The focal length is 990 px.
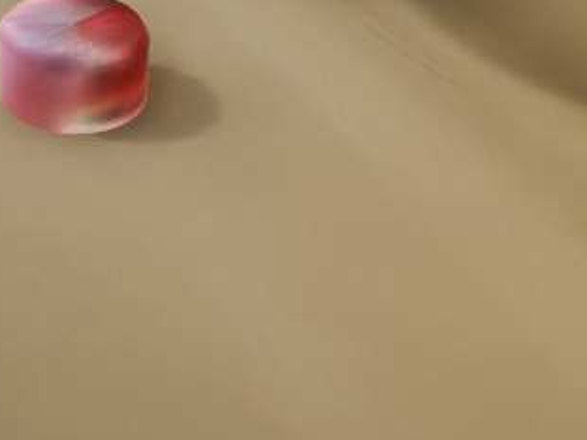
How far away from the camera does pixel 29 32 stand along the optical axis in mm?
203

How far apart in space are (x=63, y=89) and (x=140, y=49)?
0.74 inches

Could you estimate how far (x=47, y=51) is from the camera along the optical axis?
0.20 metres

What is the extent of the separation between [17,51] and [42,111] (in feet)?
0.04

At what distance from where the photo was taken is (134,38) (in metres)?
0.21

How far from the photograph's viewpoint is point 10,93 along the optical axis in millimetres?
205

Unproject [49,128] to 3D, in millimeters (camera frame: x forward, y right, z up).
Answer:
(205, -51, 19)

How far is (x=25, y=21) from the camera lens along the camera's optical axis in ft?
0.68

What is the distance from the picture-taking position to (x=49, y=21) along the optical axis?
0.21 metres

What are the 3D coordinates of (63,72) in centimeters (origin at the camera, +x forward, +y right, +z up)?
(19.7, -4.6, 3.0)

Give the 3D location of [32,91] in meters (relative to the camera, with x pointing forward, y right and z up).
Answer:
(0.201, -0.053, 0.027)

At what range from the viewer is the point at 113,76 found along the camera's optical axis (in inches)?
7.95

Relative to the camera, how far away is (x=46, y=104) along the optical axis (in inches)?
7.94

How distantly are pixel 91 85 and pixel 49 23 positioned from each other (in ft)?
0.06

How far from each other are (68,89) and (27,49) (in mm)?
11

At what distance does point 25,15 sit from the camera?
0.21m
